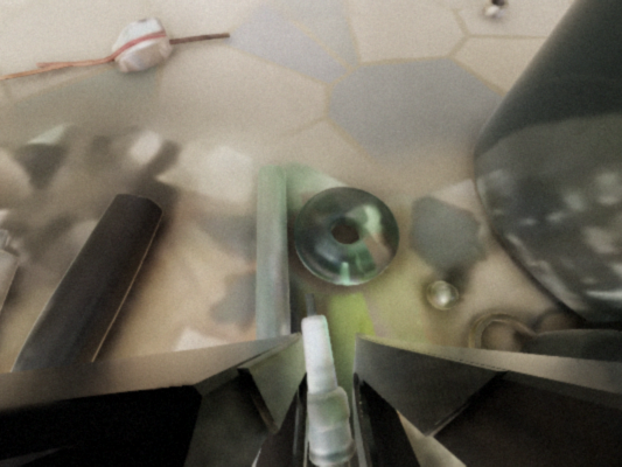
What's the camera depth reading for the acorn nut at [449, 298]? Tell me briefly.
Maybe 3.8 inches.

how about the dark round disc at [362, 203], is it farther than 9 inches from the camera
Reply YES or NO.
NO

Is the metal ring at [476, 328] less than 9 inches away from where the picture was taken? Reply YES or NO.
YES

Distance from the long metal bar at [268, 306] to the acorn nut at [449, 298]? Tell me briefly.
Around 2.7 inches.

